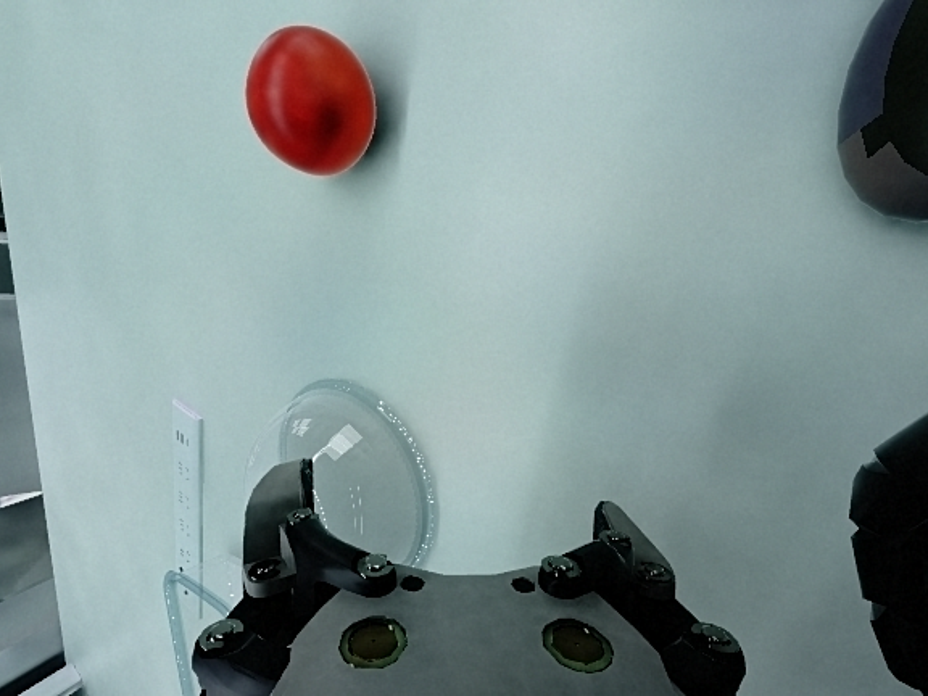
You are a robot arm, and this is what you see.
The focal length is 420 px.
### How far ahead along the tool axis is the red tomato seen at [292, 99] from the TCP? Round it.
roughly 6 cm

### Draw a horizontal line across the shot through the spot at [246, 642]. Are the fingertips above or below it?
above

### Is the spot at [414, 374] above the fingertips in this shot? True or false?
true

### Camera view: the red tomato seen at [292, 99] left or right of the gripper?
left

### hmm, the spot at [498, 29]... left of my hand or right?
right

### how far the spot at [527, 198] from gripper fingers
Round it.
roughly 16 cm

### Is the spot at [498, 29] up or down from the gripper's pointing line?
up

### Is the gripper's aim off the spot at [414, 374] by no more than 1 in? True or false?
false

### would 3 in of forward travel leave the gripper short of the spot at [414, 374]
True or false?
true

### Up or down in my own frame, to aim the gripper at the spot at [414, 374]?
up

